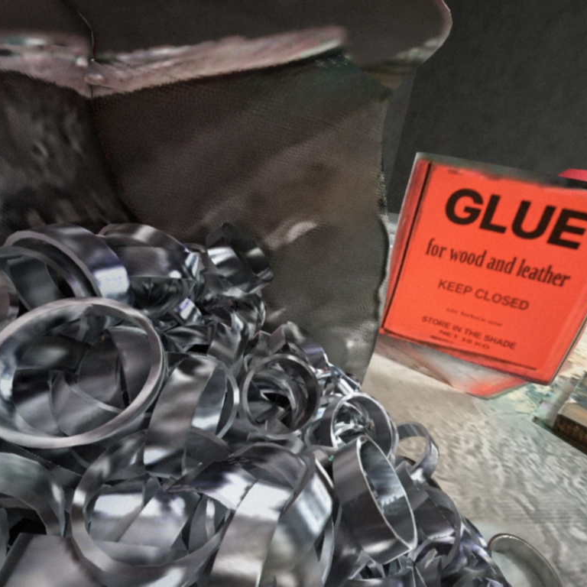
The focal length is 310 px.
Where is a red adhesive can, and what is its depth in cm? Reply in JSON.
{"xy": [490, 228], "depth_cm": 32.8}
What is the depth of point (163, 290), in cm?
14.8
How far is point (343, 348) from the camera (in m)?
0.250
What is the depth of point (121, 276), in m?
0.118
